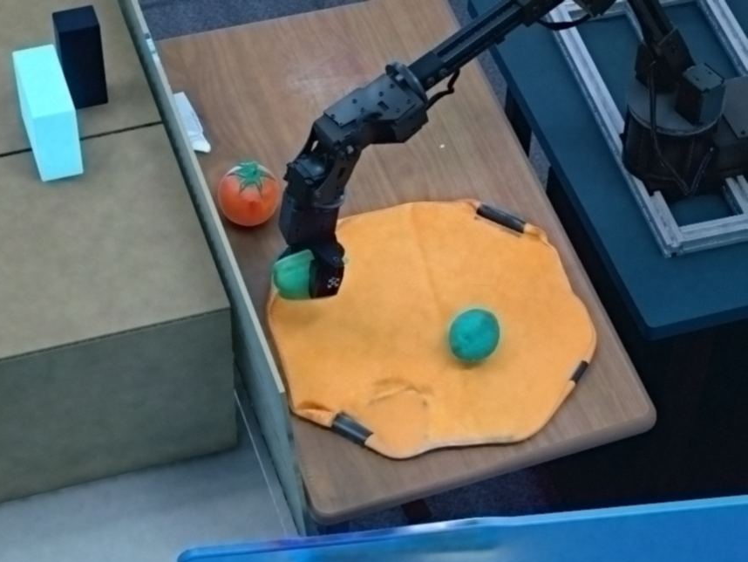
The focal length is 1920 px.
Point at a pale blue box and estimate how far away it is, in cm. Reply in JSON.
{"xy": [33, 67], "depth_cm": 179.0}
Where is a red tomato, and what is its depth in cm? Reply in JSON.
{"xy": [253, 181], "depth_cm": 187.4}
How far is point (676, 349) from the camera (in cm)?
197.0
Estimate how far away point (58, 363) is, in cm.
170.7
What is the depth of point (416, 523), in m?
2.617
